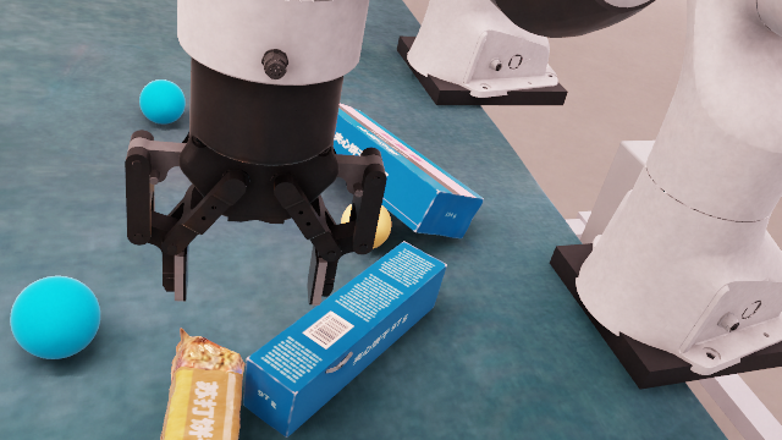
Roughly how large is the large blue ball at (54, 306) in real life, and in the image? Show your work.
Actual span ~ 6.1 cm
Endpoints: (54, 276), (54, 359)
Span in the image = 359 - 276 = 83 px
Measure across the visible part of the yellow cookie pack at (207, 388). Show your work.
Actual span ~ 5.0 cm
Endpoints: (171, 383), (241, 394)
Span in the image = sqrt((241 - 171)**2 + (394 - 383)**2) = 71 px
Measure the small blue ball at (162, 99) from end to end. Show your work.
Actual span ~ 4.9 cm
Endpoints: (152, 121), (172, 82)
Span in the image = sqrt((172 - 152)**2 + (121 - 82)**2) = 44 px
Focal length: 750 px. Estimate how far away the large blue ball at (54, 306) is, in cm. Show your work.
Distance from the camera = focal length * actual span / span in the image = 750 * 6.1 / 83 = 55.1 cm
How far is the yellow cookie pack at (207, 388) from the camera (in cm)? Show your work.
Distance from the camera = focal length * actual span / span in the image = 750 * 5.0 / 71 = 52.8 cm
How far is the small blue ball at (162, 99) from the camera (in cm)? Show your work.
Distance from the camera = focal length * actual span / span in the image = 750 * 4.9 / 44 = 83.5 cm
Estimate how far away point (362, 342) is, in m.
0.583
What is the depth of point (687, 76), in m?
0.594
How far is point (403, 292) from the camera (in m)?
0.626
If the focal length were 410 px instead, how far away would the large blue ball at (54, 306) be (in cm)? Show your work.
Distance from the camera = focal length * actual span / span in the image = 410 * 6.1 / 83 = 30.1 cm
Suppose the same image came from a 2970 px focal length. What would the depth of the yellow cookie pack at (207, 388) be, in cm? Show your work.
Distance from the camera = focal length * actual span / span in the image = 2970 * 5.0 / 71 = 209.2 cm
